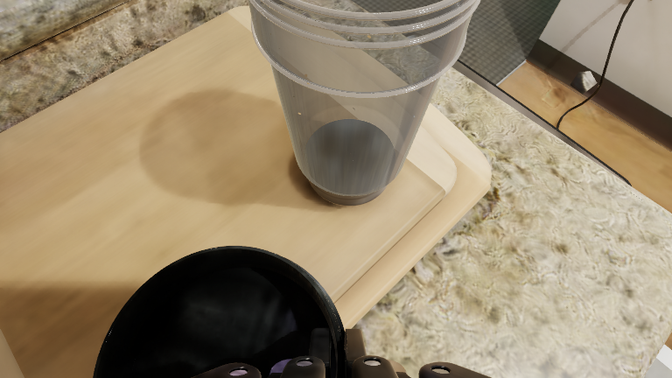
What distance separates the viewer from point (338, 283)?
0.834 feet

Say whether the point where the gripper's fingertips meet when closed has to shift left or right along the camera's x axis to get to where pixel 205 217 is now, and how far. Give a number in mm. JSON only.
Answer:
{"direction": "left", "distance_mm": 96}

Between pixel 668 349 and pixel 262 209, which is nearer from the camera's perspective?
pixel 262 209

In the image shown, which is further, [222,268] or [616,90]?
[616,90]

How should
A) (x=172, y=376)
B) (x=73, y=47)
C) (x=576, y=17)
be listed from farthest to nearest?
1. (x=576, y=17)
2. (x=73, y=47)
3. (x=172, y=376)

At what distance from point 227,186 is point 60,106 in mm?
174

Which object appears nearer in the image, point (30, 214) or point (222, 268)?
point (222, 268)

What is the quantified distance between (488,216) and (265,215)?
18.2 centimetres

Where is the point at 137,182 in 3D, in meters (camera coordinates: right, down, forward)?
(-0.152, -0.005, 0.291)

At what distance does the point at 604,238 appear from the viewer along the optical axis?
30.7 centimetres

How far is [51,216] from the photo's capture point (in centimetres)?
27.7

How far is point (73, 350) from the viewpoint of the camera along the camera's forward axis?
0.233 meters

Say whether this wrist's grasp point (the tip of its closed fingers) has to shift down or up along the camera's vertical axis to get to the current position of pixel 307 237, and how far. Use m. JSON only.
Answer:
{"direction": "up", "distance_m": 0.032}

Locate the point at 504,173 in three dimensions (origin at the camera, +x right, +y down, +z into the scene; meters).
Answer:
(0.149, -0.014, 0.336)

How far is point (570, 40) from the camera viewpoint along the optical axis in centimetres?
143.0

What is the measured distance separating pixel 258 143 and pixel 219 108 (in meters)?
0.052

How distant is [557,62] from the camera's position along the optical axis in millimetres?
1514

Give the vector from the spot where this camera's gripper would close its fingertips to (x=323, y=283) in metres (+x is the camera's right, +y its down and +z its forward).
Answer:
(-0.009, -0.003, 0.100)

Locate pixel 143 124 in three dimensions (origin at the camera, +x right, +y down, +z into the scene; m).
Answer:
(-0.161, -0.054, 0.318)

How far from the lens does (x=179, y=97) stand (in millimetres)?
333

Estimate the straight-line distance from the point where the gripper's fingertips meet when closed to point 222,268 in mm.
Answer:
66

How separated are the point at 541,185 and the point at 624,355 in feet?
0.454

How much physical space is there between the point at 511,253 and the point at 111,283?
29.2cm

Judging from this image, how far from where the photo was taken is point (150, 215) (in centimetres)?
27.8

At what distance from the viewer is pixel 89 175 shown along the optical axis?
29.4 cm

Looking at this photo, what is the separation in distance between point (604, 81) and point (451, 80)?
1.392 metres

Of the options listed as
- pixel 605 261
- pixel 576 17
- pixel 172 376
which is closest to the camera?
pixel 172 376
